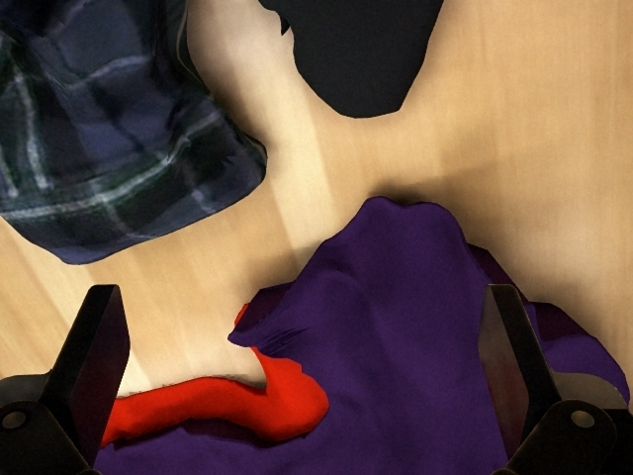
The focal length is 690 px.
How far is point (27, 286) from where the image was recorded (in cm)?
35.6

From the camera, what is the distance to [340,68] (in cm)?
26.0

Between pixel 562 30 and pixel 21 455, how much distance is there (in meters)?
0.255

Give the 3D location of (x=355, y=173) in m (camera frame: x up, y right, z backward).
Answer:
(0.030, 0.018, -0.320)

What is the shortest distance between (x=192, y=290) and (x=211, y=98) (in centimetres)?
12.5

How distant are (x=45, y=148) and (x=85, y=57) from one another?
58 mm

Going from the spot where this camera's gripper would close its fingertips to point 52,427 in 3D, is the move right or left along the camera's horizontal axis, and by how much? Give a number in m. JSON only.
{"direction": "left", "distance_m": 0.043}

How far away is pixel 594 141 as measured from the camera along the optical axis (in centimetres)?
31.3

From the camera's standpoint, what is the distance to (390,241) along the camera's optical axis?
0.325 meters

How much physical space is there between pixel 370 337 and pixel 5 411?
22.7 cm

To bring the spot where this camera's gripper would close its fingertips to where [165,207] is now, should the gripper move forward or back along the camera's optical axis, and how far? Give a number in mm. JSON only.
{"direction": "forward", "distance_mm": 103}

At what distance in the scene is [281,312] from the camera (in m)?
0.330

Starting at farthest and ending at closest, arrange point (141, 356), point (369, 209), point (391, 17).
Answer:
1. point (141, 356)
2. point (369, 209)
3. point (391, 17)

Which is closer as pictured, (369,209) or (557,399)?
(557,399)

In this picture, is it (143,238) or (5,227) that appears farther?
(5,227)

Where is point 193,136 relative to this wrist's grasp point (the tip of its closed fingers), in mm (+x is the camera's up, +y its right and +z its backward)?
(52, -46, -98)

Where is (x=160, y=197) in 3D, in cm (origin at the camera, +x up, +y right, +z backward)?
(1.6, -6.2, -27.5)

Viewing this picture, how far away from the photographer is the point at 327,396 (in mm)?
359

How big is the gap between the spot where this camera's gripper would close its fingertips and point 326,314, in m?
0.167

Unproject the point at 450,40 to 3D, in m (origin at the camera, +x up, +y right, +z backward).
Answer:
(0.081, 0.055, -0.284)

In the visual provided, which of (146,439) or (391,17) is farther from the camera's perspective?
(146,439)

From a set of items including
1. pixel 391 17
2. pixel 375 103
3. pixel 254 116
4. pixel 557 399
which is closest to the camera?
pixel 557 399

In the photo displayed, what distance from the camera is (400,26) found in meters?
0.253

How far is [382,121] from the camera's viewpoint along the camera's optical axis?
0.305 meters

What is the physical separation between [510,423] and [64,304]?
0.923 feet

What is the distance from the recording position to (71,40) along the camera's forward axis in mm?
204

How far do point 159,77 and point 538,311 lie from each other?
227 millimetres
